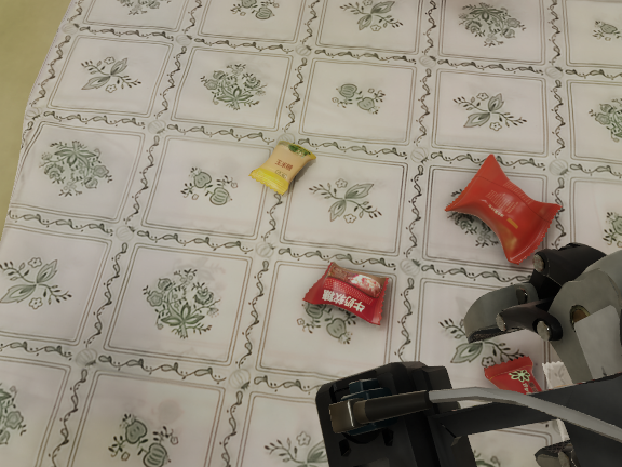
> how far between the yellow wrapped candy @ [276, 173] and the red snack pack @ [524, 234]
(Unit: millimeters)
~176 millimetres
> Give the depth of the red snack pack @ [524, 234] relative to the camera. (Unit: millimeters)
~302 millimetres
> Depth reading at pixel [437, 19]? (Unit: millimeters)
~394 millimetres
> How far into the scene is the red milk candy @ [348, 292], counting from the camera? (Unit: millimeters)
~304 millimetres
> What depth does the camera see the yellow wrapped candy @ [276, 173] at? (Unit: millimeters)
~349 millimetres
